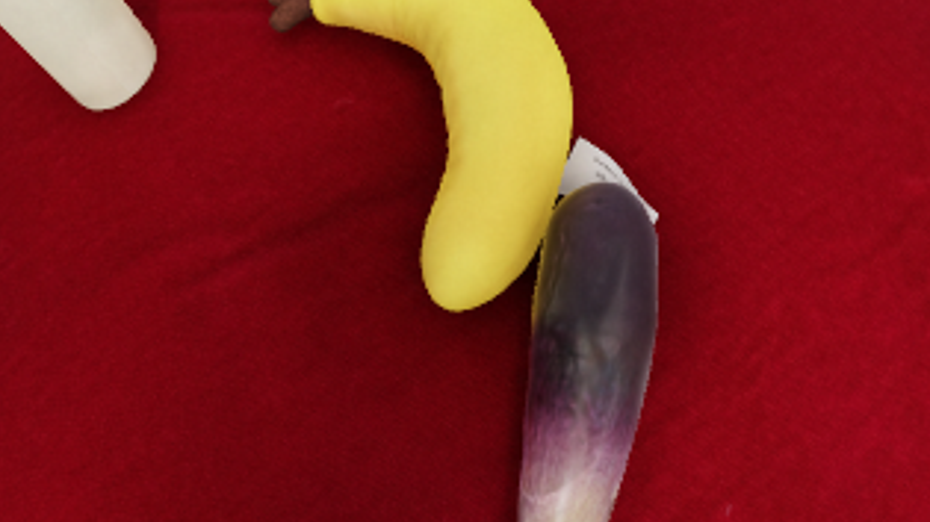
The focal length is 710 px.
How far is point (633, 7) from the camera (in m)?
0.304
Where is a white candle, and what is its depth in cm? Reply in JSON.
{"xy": [104, 51], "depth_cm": 26.9}
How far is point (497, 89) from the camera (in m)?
0.243
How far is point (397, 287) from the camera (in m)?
0.280
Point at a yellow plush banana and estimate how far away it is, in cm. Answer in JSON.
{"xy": [509, 78], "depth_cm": 24.3}
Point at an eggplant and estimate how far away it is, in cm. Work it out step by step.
Position in the image: (609, 231)
Opposite edges: (526, 394), (643, 404)
Apparent size = √((643 − 526)² + (404 − 394)²) = 117 px
Real size ≈ 3.9 cm
Distance from the camera = focal length × real size / apparent size = 710 × 3.9 / 117 = 23.7 cm
